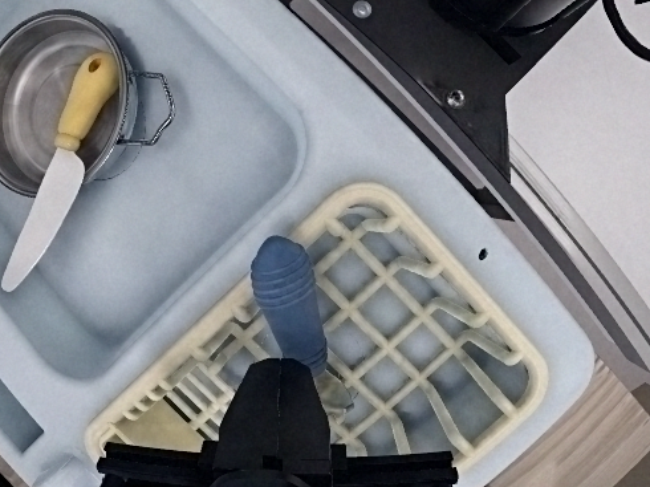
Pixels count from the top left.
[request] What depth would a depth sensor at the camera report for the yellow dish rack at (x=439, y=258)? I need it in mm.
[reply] 182 millimeters
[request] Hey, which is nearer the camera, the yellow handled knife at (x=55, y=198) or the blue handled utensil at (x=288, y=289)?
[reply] The blue handled utensil
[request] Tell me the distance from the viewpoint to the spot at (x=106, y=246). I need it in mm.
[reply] 244 millimeters
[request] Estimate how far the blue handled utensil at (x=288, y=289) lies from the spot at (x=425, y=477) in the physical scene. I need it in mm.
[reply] 78 millimeters
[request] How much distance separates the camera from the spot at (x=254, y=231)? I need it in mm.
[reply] 188 millimeters
